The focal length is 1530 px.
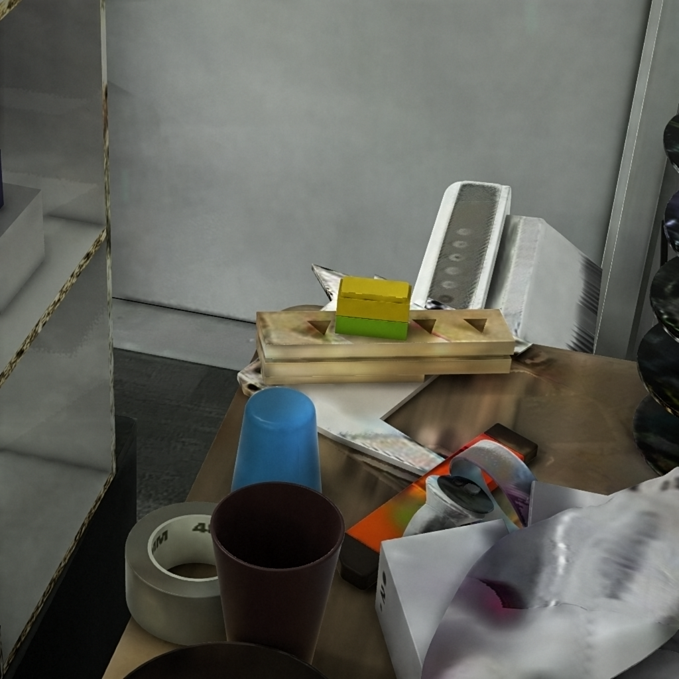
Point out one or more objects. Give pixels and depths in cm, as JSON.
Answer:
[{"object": "long wooden block", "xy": [287, 357], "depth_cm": 135.6}, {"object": "dark red cup", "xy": [280, 591], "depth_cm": 100.4}, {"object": "toy bricks", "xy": [357, 302], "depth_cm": 134.5}]

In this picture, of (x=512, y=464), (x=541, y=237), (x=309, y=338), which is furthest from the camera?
(x=541, y=237)

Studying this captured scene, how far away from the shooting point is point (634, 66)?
230.8 cm

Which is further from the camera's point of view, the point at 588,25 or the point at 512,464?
the point at 588,25

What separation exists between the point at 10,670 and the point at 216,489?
0.300 meters

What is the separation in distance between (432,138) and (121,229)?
0.592 metres

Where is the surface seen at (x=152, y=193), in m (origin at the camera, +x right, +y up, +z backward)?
(-0.321, 0.251, -2.627)

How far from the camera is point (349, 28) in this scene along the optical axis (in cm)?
237.9

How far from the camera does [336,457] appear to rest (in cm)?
130.6

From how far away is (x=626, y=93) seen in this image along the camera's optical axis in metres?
2.334

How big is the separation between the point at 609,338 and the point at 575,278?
28.2 cm

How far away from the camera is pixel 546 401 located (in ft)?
4.562

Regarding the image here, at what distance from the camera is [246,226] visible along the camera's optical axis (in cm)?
262.0

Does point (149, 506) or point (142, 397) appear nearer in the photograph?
point (149, 506)

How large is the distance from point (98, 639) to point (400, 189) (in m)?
1.060

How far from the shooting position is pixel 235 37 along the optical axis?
95.74 inches

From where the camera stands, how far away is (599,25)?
7.499ft

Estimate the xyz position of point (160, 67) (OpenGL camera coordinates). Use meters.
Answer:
(-0.292, 0.442, -2.492)
